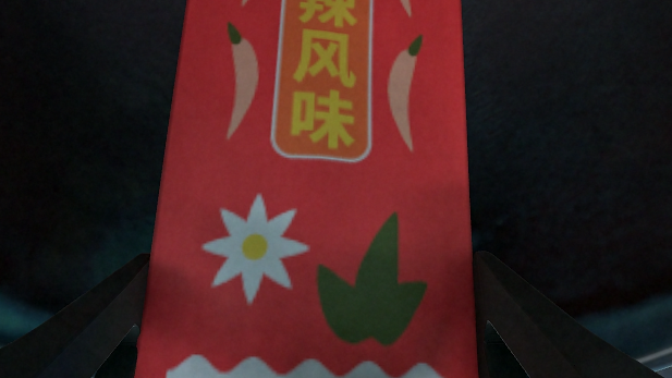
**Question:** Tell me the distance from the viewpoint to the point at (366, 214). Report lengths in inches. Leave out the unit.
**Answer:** 4.3

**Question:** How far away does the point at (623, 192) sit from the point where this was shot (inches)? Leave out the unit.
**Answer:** 6.1

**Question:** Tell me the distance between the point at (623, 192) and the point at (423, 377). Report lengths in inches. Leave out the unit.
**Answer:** 3.6

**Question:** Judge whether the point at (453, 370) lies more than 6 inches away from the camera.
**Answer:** No

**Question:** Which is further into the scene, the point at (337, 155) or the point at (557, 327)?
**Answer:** point at (337, 155)

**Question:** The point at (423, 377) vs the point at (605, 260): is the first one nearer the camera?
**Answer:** Yes

